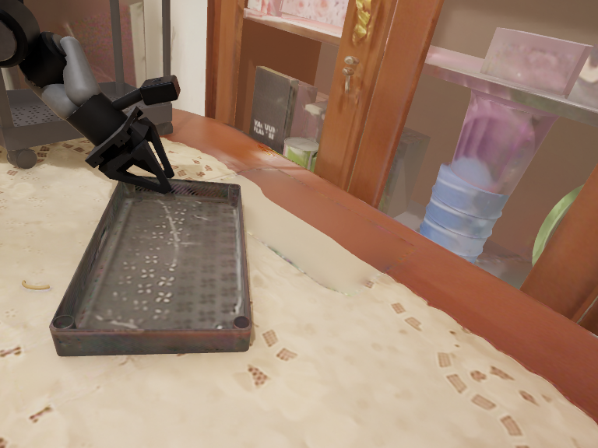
Give me the range from the camera to the dark grey tray at [200, 304]. Report lengths in cm. Tell me briefly.
I'd estimate 40.3 centimeters.
By how much does the camera's distance to the dark grey leg pole at [117, 16] exceed its distance to the dark grey caster wheel at [23, 158]? Report lengths in cm. Tell me briefly.
Something like 16.6 centimeters.
Is point [129, 135] or is point [101, 301] the farther one from the camera? Tell me briefly.
The more distant is point [129, 135].
Work out how far point [233, 265] is from the camera's viewpoint. Report lengths in cm. Tell me briefly.
46.6 centimeters from the camera.
Depth reading at point [57, 130]? Report lengths in cm. Tell me briefly.
Roughly 58.4 centimeters from the viewpoint.
